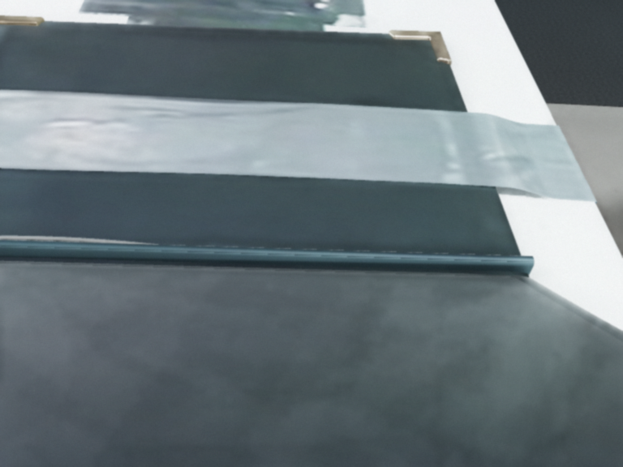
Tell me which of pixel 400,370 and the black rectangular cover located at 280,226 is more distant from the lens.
black rectangular cover located at 280,226
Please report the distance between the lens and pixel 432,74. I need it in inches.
11.4
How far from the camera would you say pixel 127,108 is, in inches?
10.1
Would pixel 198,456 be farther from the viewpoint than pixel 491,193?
Nope.
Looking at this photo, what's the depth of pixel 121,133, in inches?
9.6
